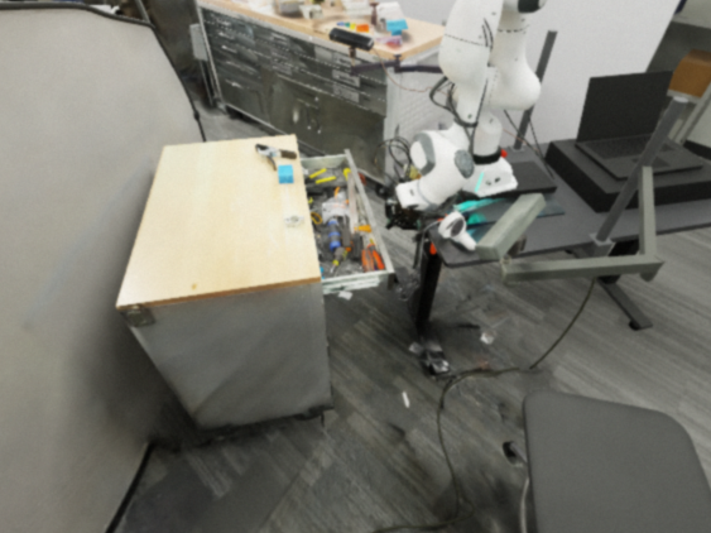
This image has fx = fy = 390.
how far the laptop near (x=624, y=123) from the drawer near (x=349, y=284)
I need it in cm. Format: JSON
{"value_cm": 127}
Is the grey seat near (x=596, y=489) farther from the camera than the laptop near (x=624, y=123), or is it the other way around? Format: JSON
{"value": "laptop"}
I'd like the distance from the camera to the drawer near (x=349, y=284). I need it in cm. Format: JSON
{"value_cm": 105}
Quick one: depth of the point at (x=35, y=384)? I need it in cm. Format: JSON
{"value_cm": 102}
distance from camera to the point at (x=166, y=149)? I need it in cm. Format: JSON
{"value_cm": 134}
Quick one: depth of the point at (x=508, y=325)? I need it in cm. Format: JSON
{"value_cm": 190}
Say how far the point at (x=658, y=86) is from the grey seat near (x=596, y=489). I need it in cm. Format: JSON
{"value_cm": 139}
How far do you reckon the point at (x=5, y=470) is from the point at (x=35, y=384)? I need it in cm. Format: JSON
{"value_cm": 19}
